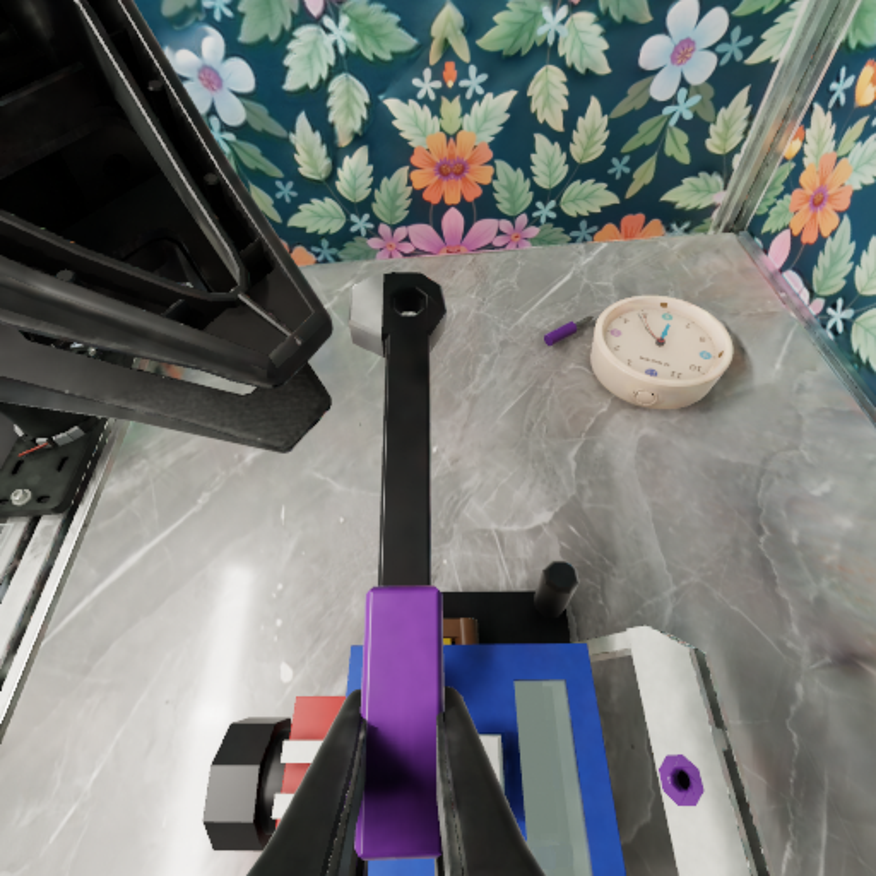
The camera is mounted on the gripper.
The left/right displacement of the round clock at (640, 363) relative to the tool tip is twenty-one centimetres right.
Ignoring sideways offset, the round clock is ahead of the fingertips along the tool axis by thirty-eight centimetres.
